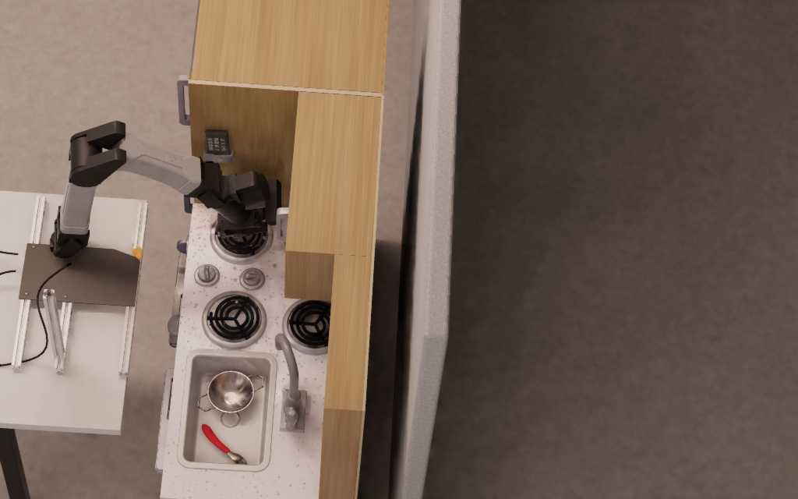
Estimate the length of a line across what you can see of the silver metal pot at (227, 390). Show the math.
True span ≈ 8.9 cm
Edge pixels: (229, 413), (232, 371)
Span in pixels = √((232 - 229)² + (413 - 371)²) = 42 px
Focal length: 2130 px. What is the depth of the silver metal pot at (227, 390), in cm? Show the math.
Distance from the camera = focal length × true span / span in pixels = 2130 × 8.9 / 42 = 451.4 cm
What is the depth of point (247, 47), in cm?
422.2
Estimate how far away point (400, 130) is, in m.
5.408
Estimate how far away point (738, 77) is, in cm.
555.1
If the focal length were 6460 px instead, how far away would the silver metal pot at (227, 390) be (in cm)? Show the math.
Distance from the camera = focal length × true span / span in pixels = 6460 × 8.9 / 42 = 1368.9 cm
